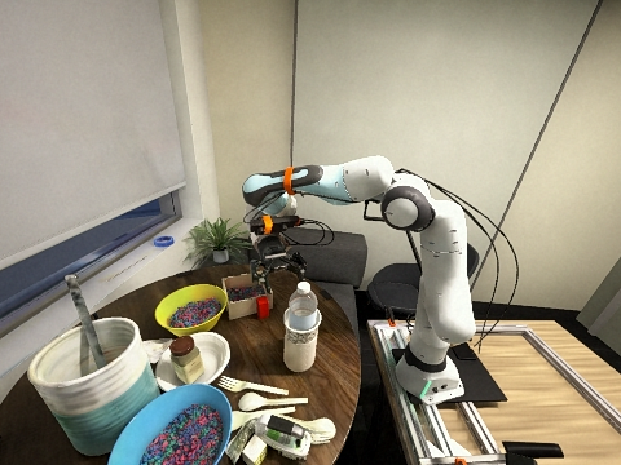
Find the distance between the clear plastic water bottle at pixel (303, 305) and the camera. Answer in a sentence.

Looking through the camera, the clear plastic water bottle at pixel (303, 305) is about 20.2 inches away.

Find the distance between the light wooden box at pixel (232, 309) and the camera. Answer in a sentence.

Looking through the camera, the light wooden box at pixel (232, 309) is about 28.5 inches away.

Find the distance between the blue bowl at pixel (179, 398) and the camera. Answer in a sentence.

Looking through the camera, the blue bowl at pixel (179, 398) is about 19.4 inches away.

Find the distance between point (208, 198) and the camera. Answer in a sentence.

Looking through the camera, point (208, 198) is about 74.0 inches away.

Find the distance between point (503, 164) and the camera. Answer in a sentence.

Looking through the camera, point (503, 164) is about 66.7 inches away.

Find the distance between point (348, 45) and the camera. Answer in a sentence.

Looking through the camera, point (348, 45) is about 59.1 inches away.

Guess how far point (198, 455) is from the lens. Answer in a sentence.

The z-distance from the camera to point (198, 455) is 16.8 inches.

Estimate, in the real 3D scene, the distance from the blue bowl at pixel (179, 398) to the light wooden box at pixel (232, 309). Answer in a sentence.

The segment joining the blue bowl at pixel (179, 398) and the light wooden box at pixel (232, 309) has a length of 9.9 inches.

